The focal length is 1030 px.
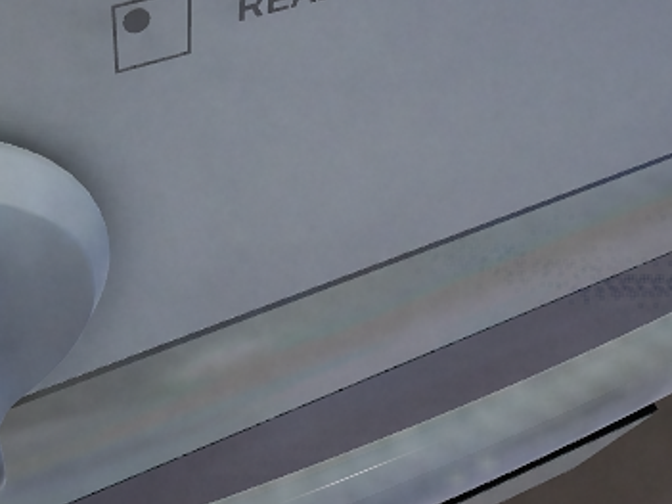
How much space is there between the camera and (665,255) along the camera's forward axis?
36.6 cm

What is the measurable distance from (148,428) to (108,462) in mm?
18

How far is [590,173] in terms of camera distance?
20.2 cm

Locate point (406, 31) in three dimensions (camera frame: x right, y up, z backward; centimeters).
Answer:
(1.0, 3.1, -14.5)

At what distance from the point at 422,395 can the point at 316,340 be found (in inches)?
5.06

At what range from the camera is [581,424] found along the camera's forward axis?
0.243 metres

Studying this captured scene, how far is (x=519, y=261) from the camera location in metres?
0.283

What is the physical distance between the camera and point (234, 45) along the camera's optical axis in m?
0.129

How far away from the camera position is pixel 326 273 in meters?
0.178

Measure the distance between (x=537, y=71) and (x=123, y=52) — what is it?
0.075 meters

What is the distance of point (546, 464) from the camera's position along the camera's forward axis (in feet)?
2.542

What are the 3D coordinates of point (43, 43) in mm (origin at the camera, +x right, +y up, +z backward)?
(-33, 24, -113)

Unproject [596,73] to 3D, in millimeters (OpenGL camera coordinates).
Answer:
(43, 30, -178)

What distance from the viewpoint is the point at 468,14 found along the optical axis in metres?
0.150

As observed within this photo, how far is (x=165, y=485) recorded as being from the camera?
12.06 inches

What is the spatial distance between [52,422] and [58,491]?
0.054 meters
